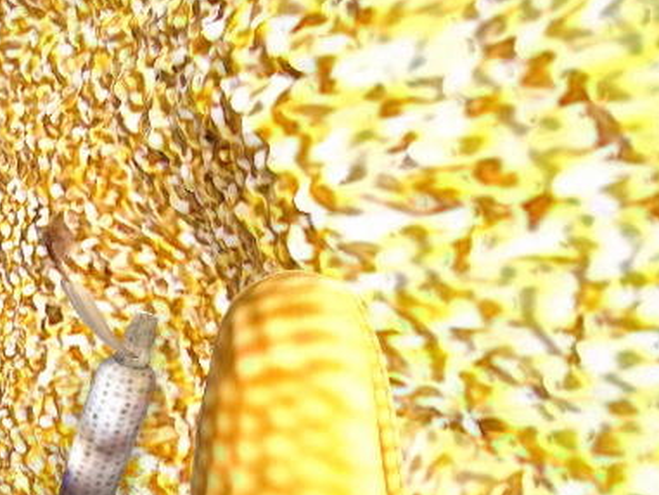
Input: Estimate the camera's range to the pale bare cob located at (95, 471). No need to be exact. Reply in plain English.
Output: It's 37 centimeters away.
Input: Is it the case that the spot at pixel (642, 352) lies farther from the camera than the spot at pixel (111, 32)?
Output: No
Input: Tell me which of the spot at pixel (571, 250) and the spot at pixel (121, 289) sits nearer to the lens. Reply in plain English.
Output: That would be the spot at pixel (571, 250).
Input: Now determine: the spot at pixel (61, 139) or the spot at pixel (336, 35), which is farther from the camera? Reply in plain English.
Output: My answer is the spot at pixel (61, 139).
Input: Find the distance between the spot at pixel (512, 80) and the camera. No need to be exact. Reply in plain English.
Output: I'd say 27 centimeters.
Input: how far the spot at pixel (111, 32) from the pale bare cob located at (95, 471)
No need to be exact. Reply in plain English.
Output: Straight line: 24 centimeters.
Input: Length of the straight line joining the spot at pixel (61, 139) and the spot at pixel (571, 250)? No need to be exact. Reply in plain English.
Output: It comes to 31 centimeters.
